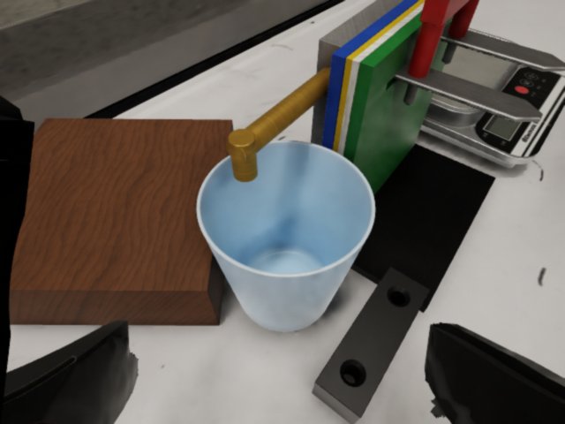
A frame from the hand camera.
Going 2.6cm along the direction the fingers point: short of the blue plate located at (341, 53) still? Yes
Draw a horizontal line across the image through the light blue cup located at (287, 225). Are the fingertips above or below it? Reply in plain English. The fingertips appear below the light blue cup located at (287, 225) in the image.
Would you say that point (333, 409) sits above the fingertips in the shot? No.
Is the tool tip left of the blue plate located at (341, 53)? Yes
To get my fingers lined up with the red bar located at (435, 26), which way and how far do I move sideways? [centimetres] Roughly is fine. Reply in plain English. Something like 6cm to the right.
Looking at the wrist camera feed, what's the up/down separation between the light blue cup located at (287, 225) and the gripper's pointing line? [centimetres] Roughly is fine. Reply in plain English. You need 2cm up.
